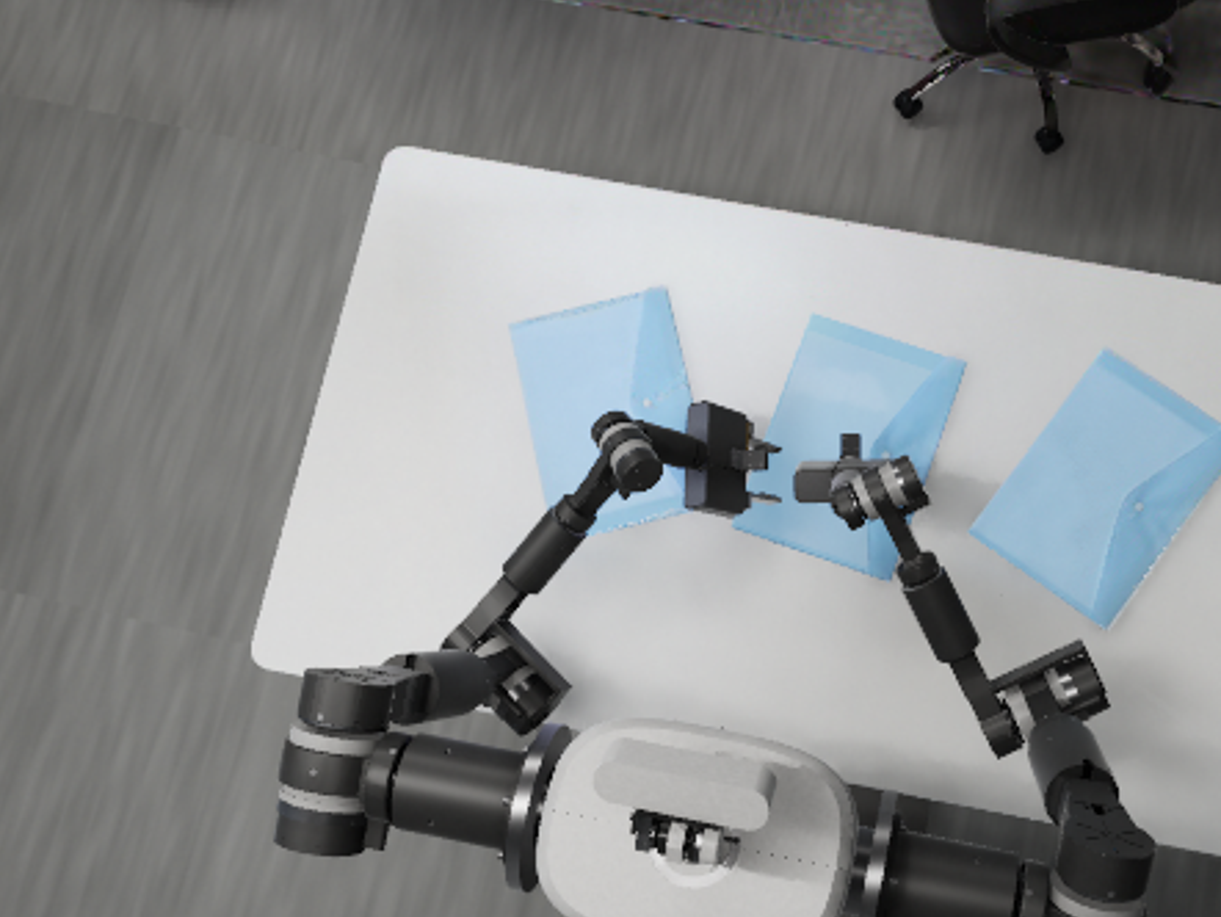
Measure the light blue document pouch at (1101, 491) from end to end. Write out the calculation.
Real size ≈ 34.0 cm
Opposite edges: (1037, 582), (1173, 391)
Size in the image = √((1173 - 1037)² + (582 - 391)²) = 234 px
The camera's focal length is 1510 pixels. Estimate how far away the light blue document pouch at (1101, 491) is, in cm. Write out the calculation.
Depth = focal length × real size / size in the image = 1510 × 34.0 / 234 = 219.4 cm
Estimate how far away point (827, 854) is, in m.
1.449
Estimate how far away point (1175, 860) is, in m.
2.763
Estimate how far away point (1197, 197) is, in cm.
302.9
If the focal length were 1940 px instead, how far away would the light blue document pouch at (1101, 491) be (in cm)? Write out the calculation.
Depth = focal length × real size / size in the image = 1940 × 34.0 / 234 = 281.9 cm
